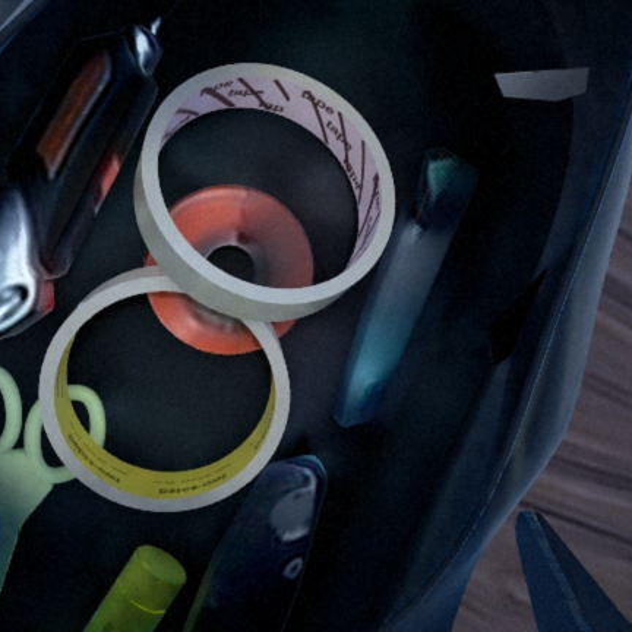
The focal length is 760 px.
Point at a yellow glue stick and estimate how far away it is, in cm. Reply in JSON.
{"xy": [132, 590], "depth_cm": 31.1}
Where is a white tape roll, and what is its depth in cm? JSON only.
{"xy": [275, 87], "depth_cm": 29.5}
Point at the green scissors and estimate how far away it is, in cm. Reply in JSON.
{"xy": [0, 487], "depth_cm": 31.5}
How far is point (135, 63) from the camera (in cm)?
28.5
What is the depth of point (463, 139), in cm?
32.6
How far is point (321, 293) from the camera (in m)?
0.27
